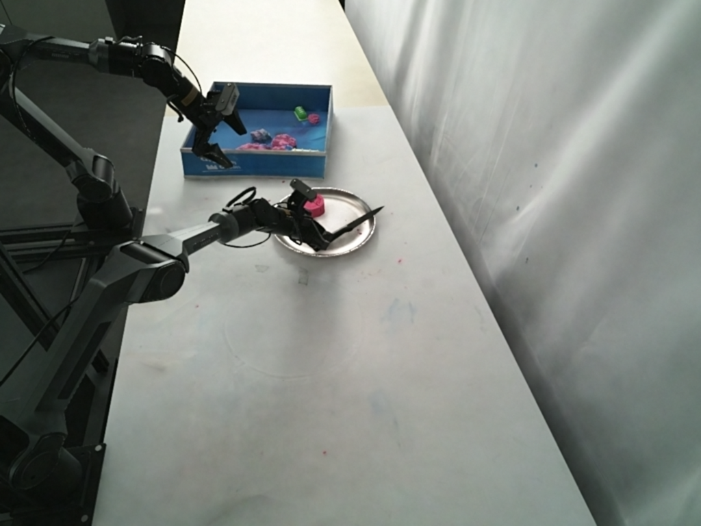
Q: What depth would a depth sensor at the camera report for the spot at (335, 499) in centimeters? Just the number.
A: 71.8
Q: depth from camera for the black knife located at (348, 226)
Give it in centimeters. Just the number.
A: 112.8
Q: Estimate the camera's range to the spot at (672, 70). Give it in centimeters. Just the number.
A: 62.1
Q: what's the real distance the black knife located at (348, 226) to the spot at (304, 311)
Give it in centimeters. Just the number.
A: 26.5
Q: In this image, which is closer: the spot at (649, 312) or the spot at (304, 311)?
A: spot at (649, 312)
